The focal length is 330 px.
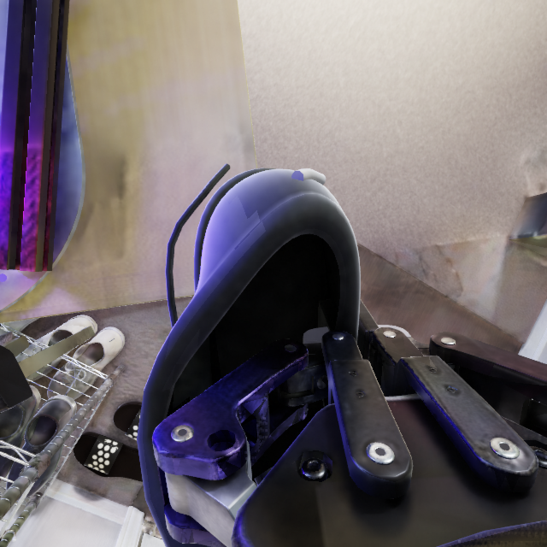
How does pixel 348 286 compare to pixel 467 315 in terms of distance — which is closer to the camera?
pixel 348 286

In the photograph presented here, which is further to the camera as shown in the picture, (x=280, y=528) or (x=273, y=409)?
(x=273, y=409)

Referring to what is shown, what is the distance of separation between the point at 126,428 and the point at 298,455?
1.24 m

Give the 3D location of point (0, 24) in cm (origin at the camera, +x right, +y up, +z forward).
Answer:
(-18.3, 16.7, 22.3)

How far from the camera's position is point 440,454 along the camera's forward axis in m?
0.07

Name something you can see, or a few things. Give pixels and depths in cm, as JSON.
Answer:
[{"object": "shoe rack", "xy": [43, 463], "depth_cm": 56.1}, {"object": "white shoe", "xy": [98, 353], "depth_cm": 107.9}]

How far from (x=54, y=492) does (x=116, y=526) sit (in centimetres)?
22.2

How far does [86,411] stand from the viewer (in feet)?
2.53

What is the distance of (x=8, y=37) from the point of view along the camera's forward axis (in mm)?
203

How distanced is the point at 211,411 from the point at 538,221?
1632 millimetres

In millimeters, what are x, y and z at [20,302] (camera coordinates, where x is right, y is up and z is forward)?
(-180, -20, 237)

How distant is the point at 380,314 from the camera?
1.31m

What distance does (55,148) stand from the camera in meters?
0.23

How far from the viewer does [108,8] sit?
0.24m

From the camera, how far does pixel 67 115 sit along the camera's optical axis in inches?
9.17

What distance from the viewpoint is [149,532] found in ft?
3.64

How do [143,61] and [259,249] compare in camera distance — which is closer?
[259,249]

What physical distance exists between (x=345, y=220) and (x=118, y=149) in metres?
0.21
